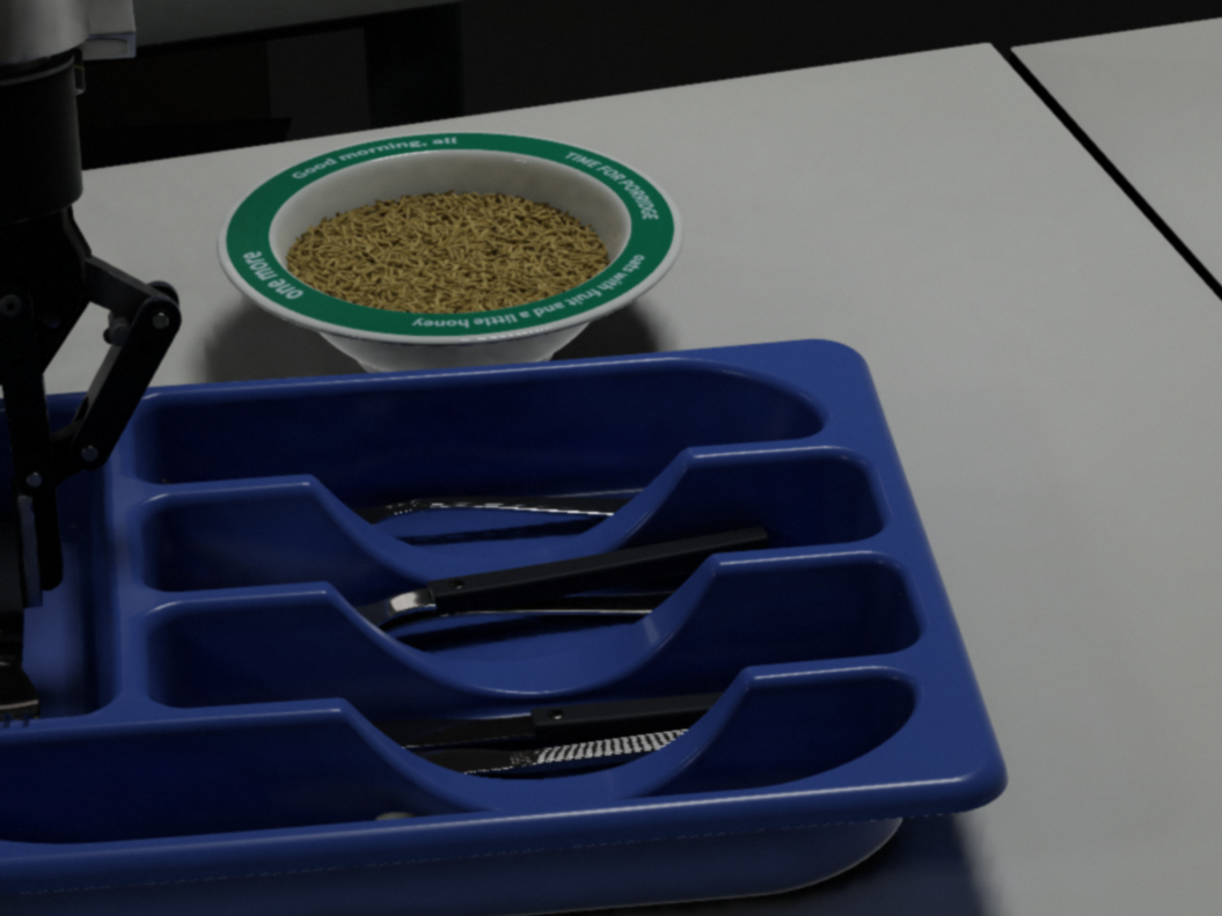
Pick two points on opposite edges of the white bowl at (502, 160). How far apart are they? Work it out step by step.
Physical size: about 16.5 cm
Edge pixels: (220, 264), (683, 234)
Size in pixels = sqrt((683 - 220)^2 + (264 - 234)^2) = 464 px
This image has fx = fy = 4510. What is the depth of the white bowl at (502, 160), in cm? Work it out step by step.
Distance from the camera = focal length * physical size / size in pixels = 4510 * 16.5 / 464 = 160.4 cm
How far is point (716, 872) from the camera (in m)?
1.330
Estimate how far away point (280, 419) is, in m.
1.520
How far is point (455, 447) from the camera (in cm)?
153.4
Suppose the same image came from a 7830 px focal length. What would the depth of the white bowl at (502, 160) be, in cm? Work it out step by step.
Distance from the camera = focal length * physical size / size in pixels = 7830 * 16.5 / 464 = 278.4 cm
